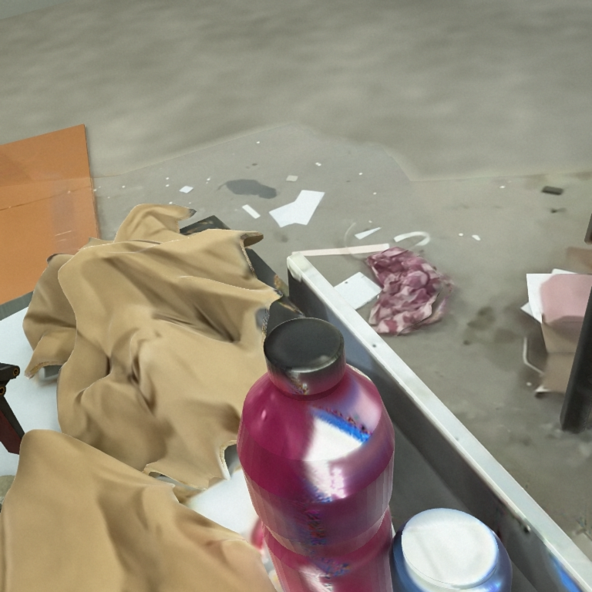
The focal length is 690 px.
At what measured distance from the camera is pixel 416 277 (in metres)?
1.762

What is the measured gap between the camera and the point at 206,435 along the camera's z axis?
563mm

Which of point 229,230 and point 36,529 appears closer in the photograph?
point 36,529

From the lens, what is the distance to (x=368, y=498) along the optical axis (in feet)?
1.166

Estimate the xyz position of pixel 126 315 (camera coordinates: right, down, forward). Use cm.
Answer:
(-14.7, 1.7, 59.4)

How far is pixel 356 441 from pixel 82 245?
1.917 meters

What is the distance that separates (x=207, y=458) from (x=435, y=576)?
0.243 m

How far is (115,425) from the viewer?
23.14 inches

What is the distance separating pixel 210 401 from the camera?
0.570m

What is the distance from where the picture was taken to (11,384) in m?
0.686

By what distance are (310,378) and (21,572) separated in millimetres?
318

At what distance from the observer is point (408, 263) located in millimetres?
1801

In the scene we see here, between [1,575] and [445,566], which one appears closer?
[445,566]

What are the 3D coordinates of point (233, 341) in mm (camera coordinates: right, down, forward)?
(-59, 43, 647)

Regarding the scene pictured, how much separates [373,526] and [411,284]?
1410 mm

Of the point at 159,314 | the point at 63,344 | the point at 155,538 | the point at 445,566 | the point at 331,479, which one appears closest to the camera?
the point at 331,479

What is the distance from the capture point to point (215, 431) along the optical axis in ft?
1.850
